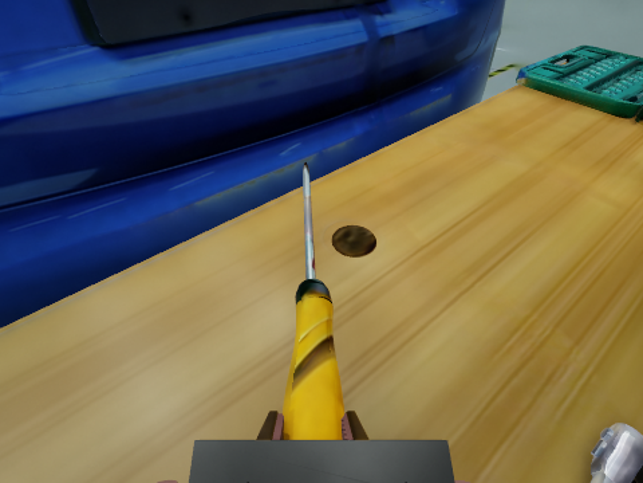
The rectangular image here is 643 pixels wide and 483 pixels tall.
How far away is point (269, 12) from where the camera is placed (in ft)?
1.495

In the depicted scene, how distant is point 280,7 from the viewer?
18.10 inches

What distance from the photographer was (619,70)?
636 mm

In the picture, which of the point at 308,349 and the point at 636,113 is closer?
the point at 308,349

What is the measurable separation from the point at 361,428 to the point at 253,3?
495 millimetres

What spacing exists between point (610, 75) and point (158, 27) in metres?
0.727

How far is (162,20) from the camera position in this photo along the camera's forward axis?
1.277 feet

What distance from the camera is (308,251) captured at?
0.227 meters

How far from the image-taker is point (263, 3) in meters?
0.444

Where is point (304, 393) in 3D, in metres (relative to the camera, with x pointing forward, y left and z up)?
(0.149, 0.008, -0.067)

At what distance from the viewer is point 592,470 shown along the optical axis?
0.653 ft

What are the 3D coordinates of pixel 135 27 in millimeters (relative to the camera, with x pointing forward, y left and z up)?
(378, 212, 240)

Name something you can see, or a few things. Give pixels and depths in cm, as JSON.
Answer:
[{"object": "green socket set case", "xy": [604, 83], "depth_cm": 62.1}, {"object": "yellow handled screwdriver", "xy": [315, 374], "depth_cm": 15.5}]

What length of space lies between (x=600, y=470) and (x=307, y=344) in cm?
17.8

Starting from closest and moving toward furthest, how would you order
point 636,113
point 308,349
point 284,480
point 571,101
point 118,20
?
point 284,480, point 308,349, point 118,20, point 636,113, point 571,101

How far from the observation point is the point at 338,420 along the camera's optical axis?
0.476 ft

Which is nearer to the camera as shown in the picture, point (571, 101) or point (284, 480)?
point (284, 480)

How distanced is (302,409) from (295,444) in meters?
0.119
